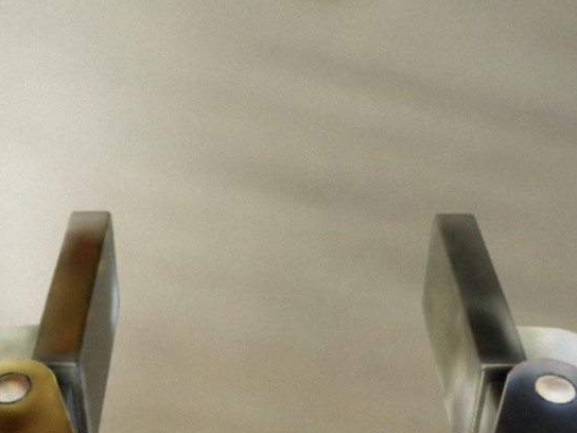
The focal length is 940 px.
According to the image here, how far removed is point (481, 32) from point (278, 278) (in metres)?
0.112

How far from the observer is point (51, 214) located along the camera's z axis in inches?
12.19

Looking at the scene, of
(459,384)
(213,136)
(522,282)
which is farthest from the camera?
(522,282)

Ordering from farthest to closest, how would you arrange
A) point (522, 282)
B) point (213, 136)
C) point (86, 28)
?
point (522, 282), point (213, 136), point (86, 28)

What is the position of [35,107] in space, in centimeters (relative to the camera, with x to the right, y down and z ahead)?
(-7.8, -3.4, 28.5)

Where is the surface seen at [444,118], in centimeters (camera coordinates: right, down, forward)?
(5.0, -3.1, 30.1)

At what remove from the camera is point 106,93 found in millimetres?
284

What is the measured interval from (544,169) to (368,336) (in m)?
0.091

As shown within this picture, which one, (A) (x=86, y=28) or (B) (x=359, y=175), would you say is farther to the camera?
(B) (x=359, y=175)

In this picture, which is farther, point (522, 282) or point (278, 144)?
point (522, 282)

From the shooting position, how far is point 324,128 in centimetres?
29.9

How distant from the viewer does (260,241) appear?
32.4 cm

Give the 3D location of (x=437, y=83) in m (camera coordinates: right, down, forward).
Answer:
(0.046, -0.042, 0.293)

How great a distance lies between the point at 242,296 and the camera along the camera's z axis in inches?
13.34

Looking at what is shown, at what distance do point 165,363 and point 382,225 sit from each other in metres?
0.099

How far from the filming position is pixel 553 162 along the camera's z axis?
315 mm

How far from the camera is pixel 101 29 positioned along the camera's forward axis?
0.271 m

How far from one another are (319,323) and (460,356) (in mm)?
211

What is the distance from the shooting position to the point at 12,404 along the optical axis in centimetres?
11.6

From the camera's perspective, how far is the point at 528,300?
0.352 m

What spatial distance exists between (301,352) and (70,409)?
0.771ft

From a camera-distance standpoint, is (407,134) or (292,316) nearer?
(407,134)

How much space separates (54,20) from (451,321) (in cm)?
16.9
